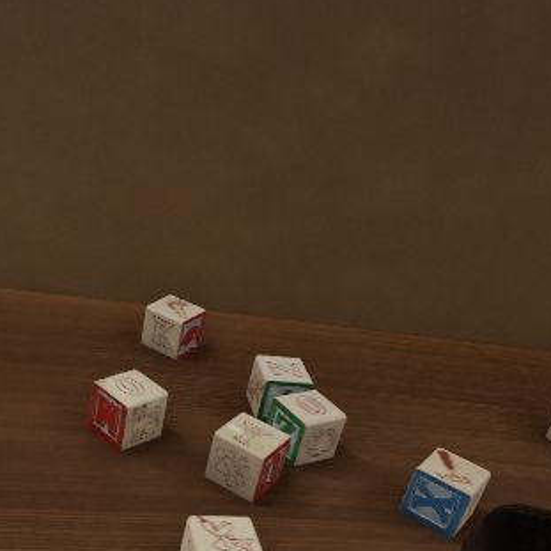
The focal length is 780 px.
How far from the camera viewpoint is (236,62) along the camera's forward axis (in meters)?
0.538

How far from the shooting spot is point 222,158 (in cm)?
56.0

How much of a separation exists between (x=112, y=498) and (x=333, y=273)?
290mm

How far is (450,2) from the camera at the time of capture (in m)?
0.553

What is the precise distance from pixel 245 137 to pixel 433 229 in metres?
0.157

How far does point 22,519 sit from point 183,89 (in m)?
0.309

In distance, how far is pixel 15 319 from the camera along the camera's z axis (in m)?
0.520

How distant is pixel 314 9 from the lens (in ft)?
1.760

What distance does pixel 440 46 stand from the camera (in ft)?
1.846

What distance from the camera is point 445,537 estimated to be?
0.409 metres

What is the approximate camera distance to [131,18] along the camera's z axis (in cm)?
51.4

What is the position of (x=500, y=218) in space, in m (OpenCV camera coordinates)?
(0.157, -0.036, 0.620)

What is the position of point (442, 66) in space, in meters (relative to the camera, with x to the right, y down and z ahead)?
(0.102, -0.130, 0.568)
